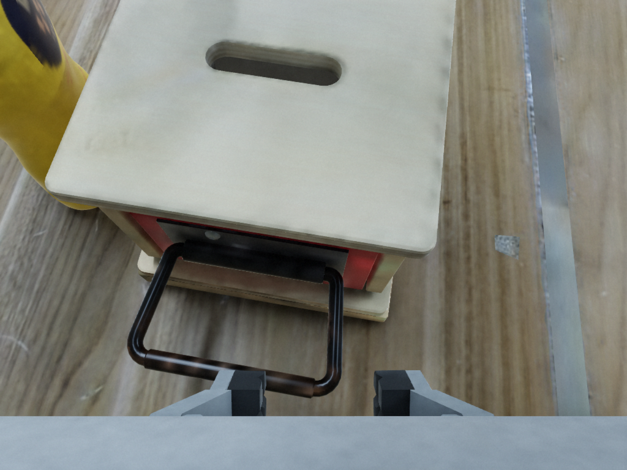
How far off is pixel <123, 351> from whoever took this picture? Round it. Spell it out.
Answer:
twenty-eight centimetres
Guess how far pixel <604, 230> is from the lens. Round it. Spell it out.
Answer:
thirty-one centimetres
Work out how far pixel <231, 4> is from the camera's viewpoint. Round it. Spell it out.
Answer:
twenty-one centimetres
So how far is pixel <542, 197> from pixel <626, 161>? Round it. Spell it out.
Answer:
seven centimetres
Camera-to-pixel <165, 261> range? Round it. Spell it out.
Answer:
twenty-two centimetres
